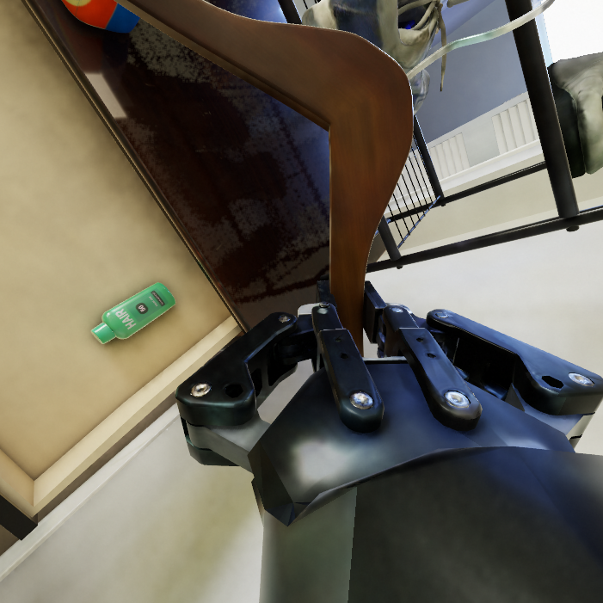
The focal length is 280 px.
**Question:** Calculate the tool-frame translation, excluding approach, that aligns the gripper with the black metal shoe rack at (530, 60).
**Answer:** Lining the jaws up with the black metal shoe rack at (530, 60) requires a translation of 162 mm right and 151 mm up.

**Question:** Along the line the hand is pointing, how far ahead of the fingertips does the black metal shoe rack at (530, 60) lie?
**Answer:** Along where the gripper points, the separation between its tips and the black metal shoe rack at (530, 60) is 116 mm.

